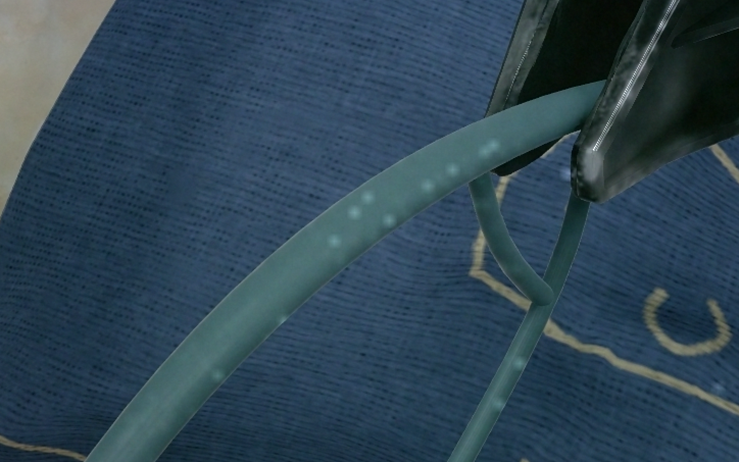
depth of the point at (321, 443): 652 millimetres
the teal plastic clothes hanger at (205, 354) camera distance: 267 millimetres
nearer item, the point at (217, 363) vs the point at (425, 252): the point at (217, 363)
measured depth of the point at (331, 342): 637 millimetres
distance from the point at (321, 443) to the teal plastic clothes hanger at (205, 354): 390 millimetres
